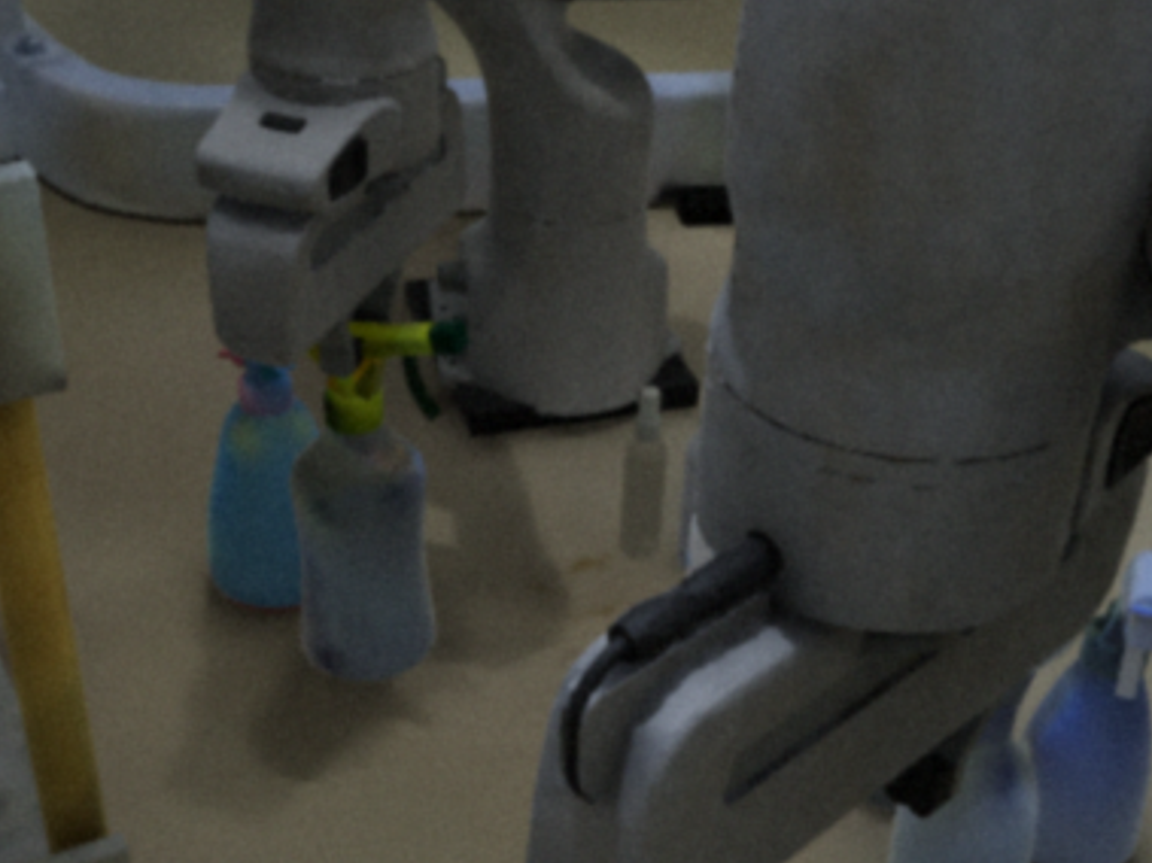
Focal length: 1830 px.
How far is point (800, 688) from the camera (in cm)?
40.9
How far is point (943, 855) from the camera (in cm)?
88.4
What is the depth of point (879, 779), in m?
0.463
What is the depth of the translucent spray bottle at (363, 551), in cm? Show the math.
Actual size: about 6.7 cm
Edge pixels: (301, 556), (425, 548)
Size in pixels = sqrt((425 - 301)^2 + (556 - 548)^2) = 124 px
Distance from the camera = focal length * actual size / size in pixels = 1830 * 6.7 / 124 = 98.9 cm
